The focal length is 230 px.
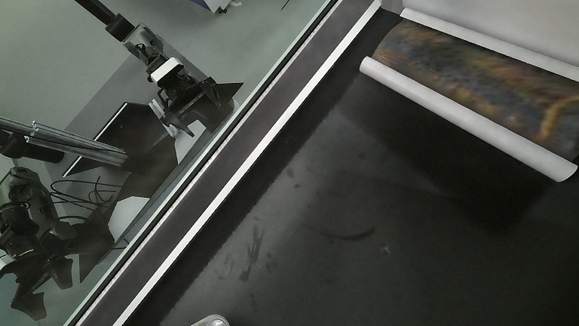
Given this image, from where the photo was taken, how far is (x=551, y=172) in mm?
391

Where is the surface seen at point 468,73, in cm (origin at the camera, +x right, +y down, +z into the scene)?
(36.8, -18.4, 47.8)

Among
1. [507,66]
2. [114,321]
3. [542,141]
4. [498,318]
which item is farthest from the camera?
[114,321]

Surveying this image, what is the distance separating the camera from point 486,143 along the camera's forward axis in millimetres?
455

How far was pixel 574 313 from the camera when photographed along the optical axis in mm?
360

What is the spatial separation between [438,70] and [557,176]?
10.94 inches

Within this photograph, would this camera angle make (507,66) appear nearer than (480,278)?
No

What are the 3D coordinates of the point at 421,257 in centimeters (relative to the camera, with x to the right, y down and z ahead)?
(24.9, 17.8, 43.7)

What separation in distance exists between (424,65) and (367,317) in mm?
532

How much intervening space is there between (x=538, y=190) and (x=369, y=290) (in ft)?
1.147

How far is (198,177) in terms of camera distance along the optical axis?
17.42 inches

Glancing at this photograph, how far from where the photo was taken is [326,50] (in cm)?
50.9

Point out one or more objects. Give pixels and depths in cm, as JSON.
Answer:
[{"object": "curled sheet", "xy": [531, 89], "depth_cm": 43.9}]

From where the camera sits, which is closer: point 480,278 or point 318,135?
point 480,278

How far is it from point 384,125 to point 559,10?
31.2cm

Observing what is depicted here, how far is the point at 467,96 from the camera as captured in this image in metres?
0.474

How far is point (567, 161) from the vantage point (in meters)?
0.382

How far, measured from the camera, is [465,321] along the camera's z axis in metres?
0.395
